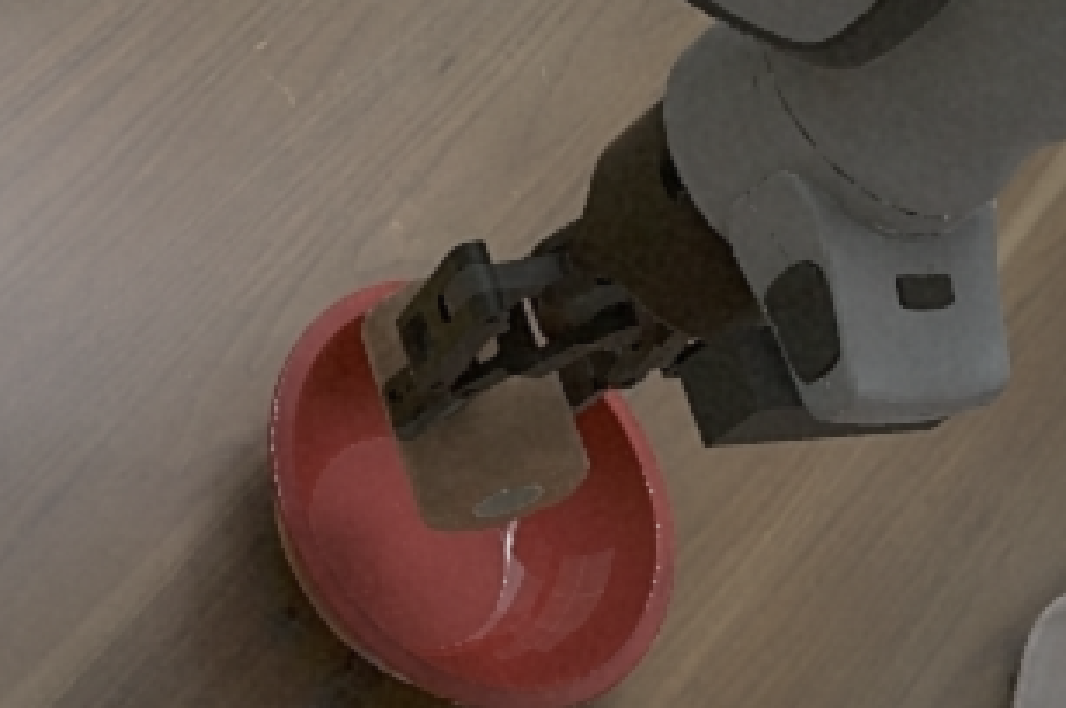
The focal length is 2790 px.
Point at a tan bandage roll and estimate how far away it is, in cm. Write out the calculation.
Position in the image: (501, 432)
Opposite edges: (413, 489), (575, 423)
Apparent span = √((575 − 413)² + (489 − 423)²) = 175 px
Real span ≈ 5.8 cm
Distance from the camera = focal length × real span ÷ apparent span = 2790 × 5.8 ÷ 175 = 92.5 cm
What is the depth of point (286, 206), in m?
1.077
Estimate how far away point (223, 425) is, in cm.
101.6
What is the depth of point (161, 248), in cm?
104.0
